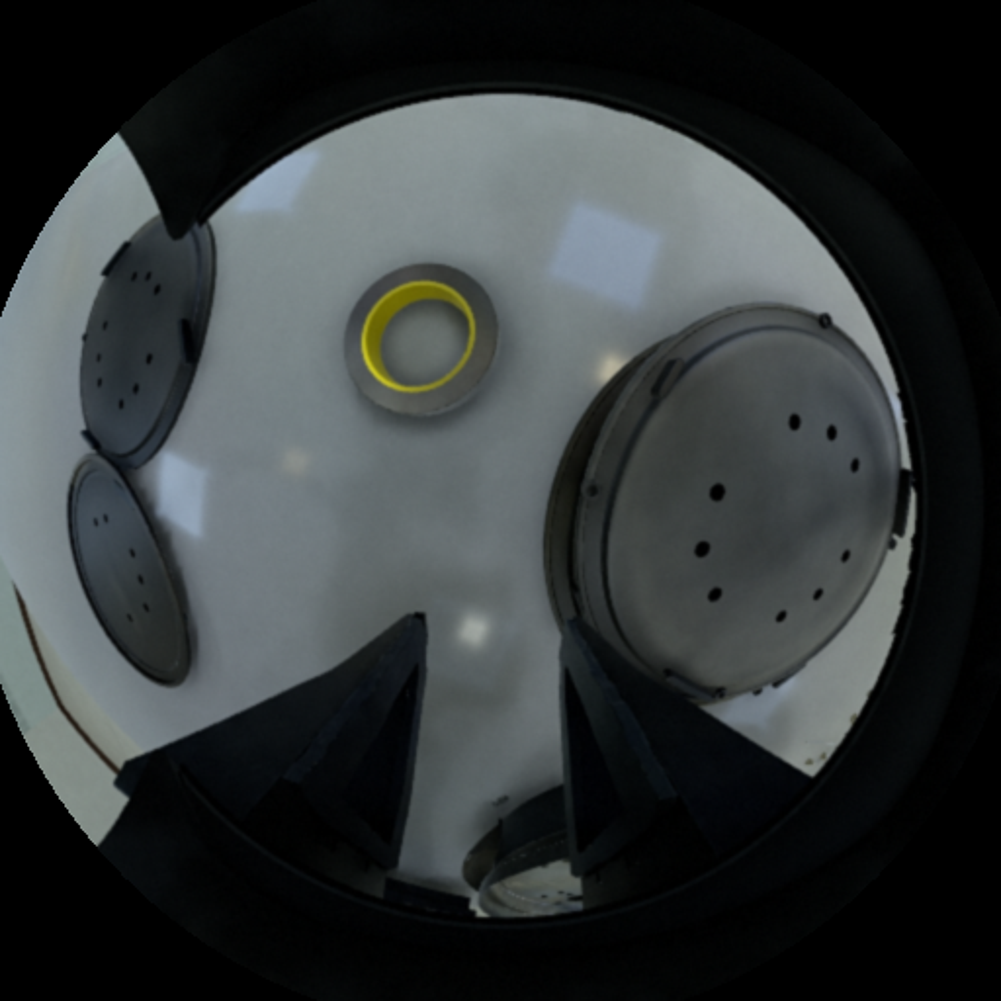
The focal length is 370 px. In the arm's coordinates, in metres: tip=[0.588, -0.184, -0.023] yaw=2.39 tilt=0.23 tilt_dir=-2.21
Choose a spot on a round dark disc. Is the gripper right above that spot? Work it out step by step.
Round dark disc: pixel (687, 571)
Going straight down, the gripper lands at: (503, 549)
Error right in the picture ≈ 0.081 m
Error up in the picture ≈ -0.001 m
Picture right, in the arm's axes = (cos(yaw), sin(yaw)) = (cos(2.39), sin(2.39)) = (-0.731, 0.683)
Picture up, in the arm's axes = (-sin(yaw), cos(yaw)) = (-0.683, -0.731)
Move = error right * picture right + error up * picture up = 0.081 * (-0.731, 0.683) + (-0.001) * (-0.683, -0.731) = (-0.059, 0.056) m
Goal = tip + move = (0.588, -0.184) + (-0.059, 0.056) = (0.529, -0.128) m
Length of the move = sqrt((-0.059)^2 + 0.056^2) = 0.081 m
Lined up (within 0.02 m)? 0.081 >= 0.02, so no
